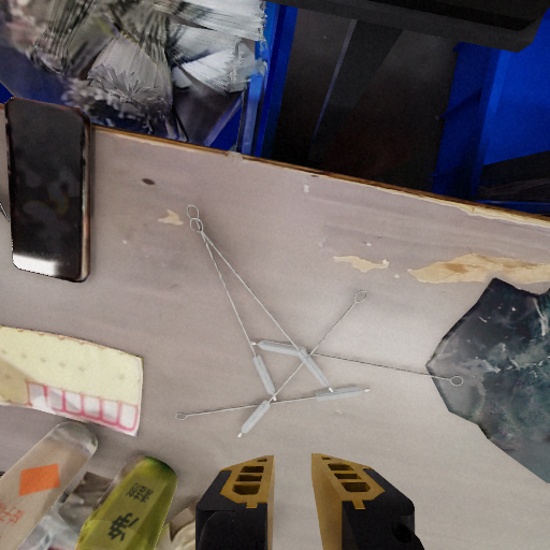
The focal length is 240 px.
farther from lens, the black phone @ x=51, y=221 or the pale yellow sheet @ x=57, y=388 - the pale yellow sheet
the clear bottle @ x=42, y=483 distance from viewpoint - 25.8 centimetres
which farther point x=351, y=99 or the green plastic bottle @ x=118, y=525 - point x=351, y=99
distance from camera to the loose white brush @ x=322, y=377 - 26.0 centimetres
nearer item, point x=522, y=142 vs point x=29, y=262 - point x=29, y=262
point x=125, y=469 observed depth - 30.9 centimetres
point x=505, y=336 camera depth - 25.1 centimetres
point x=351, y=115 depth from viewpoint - 79.1 centimetres
